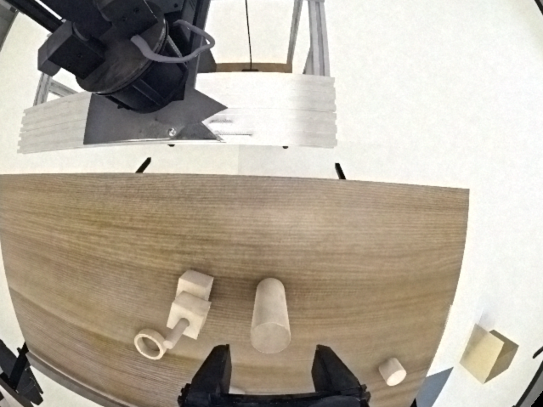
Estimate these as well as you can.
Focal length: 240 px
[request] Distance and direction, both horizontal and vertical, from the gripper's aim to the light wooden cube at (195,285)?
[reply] The offset is 0.071 m to the left and 0.020 m up.
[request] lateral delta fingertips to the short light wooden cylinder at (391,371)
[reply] Probably 0.157 m to the right.
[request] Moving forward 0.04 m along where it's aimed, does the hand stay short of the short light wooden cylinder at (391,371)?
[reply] yes
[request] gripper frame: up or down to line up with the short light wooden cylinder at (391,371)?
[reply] For pointing at the short light wooden cylinder at (391,371), the required vertical shift in the gripper's frame is down.
